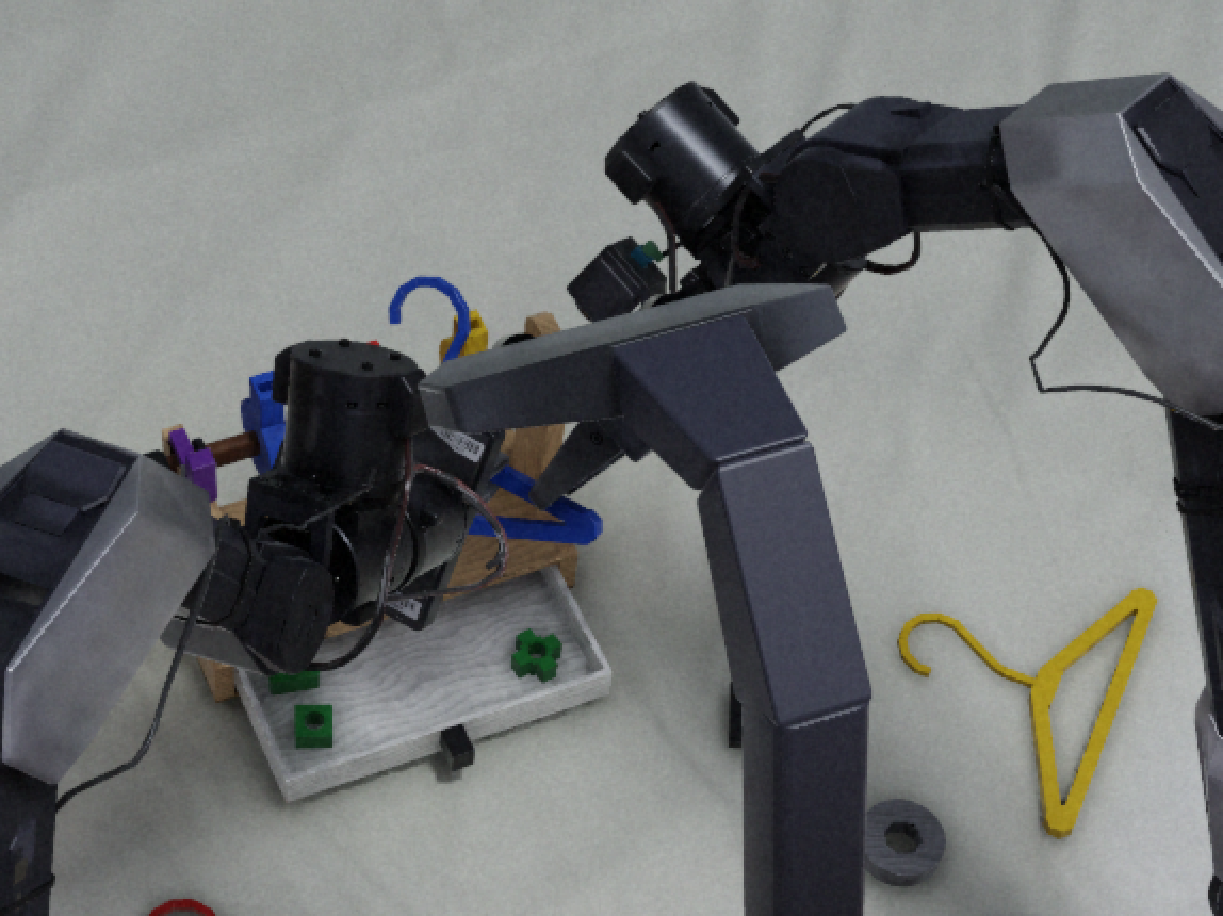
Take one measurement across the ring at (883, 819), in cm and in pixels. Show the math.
True size ≈ 5.2 cm
Edge pixels: (905, 799), (905, 885)
Apparent size = 885 - 799 = 86 px
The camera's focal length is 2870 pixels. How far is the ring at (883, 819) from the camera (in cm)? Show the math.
Depth = focal length × true size / apparent size = 2870 × 5.2 / 86 = 173.5 cm
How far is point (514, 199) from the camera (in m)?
1.956
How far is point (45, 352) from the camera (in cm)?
186.5
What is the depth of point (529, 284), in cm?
191.1
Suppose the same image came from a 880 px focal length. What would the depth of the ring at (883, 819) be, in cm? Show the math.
Depth = focal length × true size / apparent size = 880 × 5.2 / 86 = 53.2 cm
